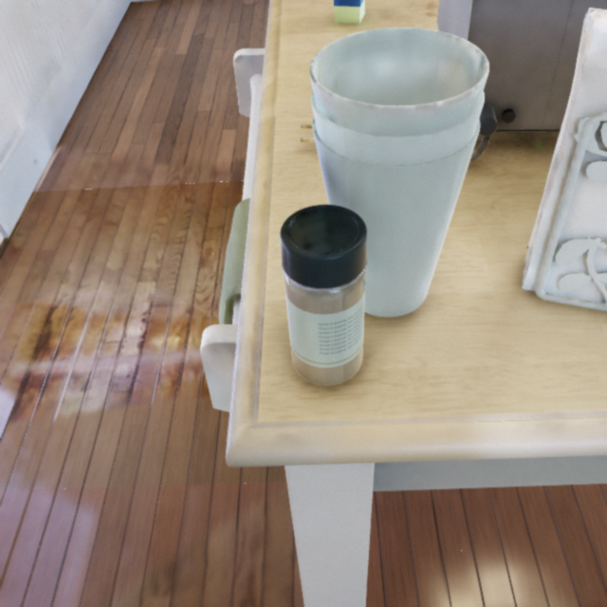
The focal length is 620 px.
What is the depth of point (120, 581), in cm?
120.3
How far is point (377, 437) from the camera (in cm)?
35.0
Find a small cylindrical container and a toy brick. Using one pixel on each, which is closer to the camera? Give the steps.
Small cylindrical container: pixel (319, 258), depth ≈ 29.9 cm
Toy brick: pixel (340, 13), depth ≈ 74.6 cm
Compare the depths: 29.9 < 74.6
Closer: small cylindrical container
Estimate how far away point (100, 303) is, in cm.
175.2
